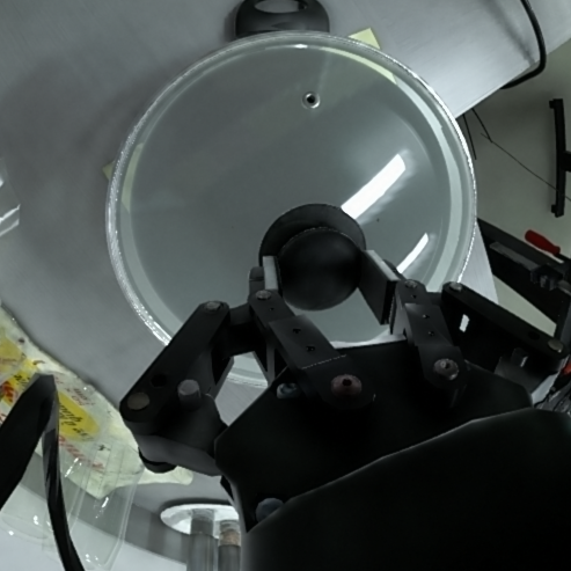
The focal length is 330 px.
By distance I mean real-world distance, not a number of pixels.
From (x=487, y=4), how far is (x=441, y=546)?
420mm

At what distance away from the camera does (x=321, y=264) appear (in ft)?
0.506

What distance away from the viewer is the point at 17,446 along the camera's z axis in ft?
0.073

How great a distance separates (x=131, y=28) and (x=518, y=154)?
1.665 metres

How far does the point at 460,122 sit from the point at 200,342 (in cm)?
145.8

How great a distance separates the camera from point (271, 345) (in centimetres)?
9.9

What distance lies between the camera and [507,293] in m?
1.624

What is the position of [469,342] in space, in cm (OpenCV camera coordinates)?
(6.9, 2.3, 11.2)

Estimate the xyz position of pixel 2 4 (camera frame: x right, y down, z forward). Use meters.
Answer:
(-0.279, -0.268, 0.154)

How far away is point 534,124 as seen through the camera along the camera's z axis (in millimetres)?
1174

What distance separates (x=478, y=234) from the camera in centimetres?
34.6

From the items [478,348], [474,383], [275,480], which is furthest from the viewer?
[478,348]

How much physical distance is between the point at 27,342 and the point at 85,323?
10.3 cm

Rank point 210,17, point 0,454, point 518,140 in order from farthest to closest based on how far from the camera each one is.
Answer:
point 518,140 → point 210,17 → point 0,454

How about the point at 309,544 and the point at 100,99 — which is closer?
the point at 309,544

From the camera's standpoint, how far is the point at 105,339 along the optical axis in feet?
1.160

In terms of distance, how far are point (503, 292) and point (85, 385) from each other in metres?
1.927

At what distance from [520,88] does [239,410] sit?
1685mm

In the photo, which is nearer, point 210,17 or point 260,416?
point 260,416

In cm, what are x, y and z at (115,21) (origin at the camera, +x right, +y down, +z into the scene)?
(-14.6, -22.6, 19.7)

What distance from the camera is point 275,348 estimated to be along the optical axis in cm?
9.6

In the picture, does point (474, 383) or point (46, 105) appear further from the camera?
point (46, 105)

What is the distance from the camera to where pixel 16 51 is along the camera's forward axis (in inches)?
7.35
